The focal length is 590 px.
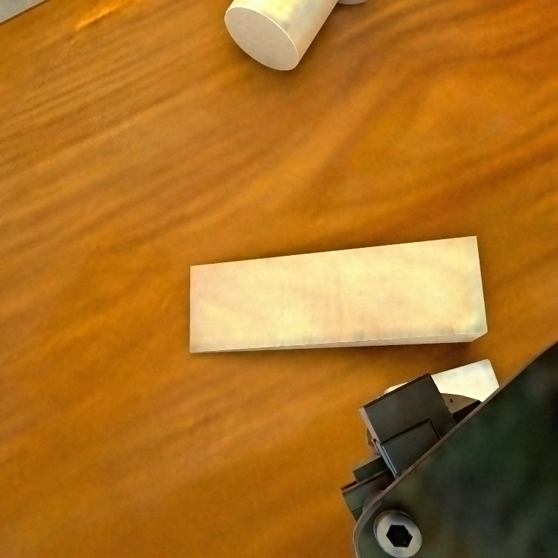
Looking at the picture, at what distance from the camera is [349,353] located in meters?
0.191

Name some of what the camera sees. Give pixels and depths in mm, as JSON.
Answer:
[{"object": "long wooden wedge block", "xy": [229, 317], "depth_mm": 192}]

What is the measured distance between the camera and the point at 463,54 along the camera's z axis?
214 millimetres

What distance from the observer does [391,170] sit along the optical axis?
205 millimetres

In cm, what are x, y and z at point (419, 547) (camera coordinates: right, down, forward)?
(1.8, 3.4, 7.4)

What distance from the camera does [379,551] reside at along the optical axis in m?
0.077

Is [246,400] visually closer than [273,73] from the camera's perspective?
Yes

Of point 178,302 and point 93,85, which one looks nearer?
point 178,302

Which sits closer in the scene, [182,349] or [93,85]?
[182,349]

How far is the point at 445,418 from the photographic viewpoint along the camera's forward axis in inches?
3.70

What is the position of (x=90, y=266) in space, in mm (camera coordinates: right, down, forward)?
(-65, -4, 204)

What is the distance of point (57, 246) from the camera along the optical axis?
0.207 metres

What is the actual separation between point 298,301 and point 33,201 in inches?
4.06

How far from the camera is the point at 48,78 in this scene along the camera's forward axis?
224 mm

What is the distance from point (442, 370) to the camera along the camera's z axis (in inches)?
7.38

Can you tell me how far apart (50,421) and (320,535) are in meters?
0.093

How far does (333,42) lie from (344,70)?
0.012m

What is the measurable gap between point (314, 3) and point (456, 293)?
0.348 ft
